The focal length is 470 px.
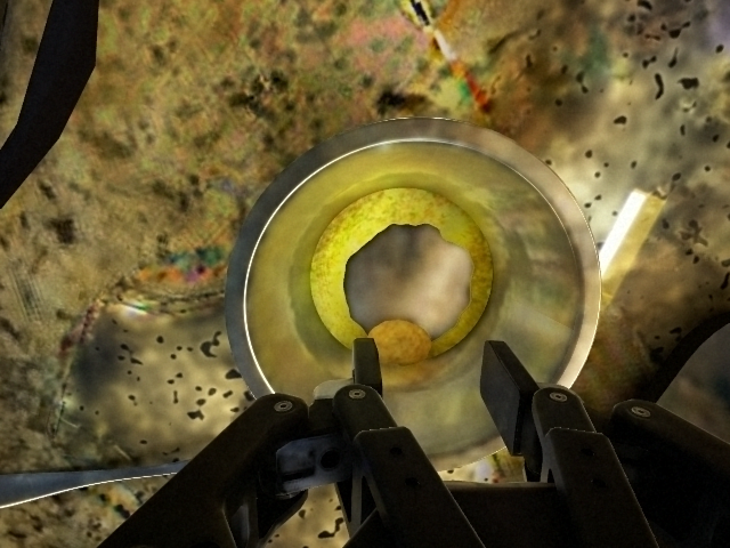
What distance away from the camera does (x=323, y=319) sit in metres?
0.22

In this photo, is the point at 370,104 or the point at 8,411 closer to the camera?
the point at 370,104

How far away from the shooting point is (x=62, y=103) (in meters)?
0.05

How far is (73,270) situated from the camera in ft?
0.71

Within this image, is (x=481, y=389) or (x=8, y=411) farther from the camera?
(x=8, y=411)

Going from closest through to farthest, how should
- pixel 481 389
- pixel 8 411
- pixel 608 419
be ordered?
pixel 608 419 → pixel 481 389 → pixel 8 411

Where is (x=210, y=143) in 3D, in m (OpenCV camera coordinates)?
(-0.067, -0.057, 0.202)

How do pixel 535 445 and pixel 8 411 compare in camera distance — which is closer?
pixel 535 445

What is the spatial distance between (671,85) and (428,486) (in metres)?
0.21

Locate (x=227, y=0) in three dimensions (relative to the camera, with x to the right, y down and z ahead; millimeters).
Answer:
(-55, -110, 187)

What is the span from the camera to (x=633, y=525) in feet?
0.25

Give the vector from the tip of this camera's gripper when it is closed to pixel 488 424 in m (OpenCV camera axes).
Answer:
(0.029, 0.031, 0.025)

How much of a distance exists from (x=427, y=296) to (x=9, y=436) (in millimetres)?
224

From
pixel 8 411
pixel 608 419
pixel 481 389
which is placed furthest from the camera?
pixel 8 411

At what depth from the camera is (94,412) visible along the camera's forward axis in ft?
0.77

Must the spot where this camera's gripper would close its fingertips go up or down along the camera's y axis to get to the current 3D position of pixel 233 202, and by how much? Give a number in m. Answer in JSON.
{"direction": "up", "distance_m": 0.063}

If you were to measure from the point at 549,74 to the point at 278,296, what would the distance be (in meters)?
0.15

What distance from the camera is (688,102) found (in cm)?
20.3

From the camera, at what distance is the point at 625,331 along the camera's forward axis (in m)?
0.23

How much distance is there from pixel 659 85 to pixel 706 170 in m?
0.05

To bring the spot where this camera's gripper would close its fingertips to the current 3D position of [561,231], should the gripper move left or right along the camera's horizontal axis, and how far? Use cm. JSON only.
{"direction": "right", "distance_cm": 4.9}

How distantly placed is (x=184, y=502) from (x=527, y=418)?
0.293 feet

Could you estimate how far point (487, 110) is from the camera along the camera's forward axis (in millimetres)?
202

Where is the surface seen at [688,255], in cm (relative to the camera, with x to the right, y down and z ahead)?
(15.4, -0.9, 22.2)

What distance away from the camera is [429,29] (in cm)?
19.2

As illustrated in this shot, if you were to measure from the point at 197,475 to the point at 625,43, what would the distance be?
0.731 ft

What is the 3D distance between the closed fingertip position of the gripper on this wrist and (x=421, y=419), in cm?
4.8
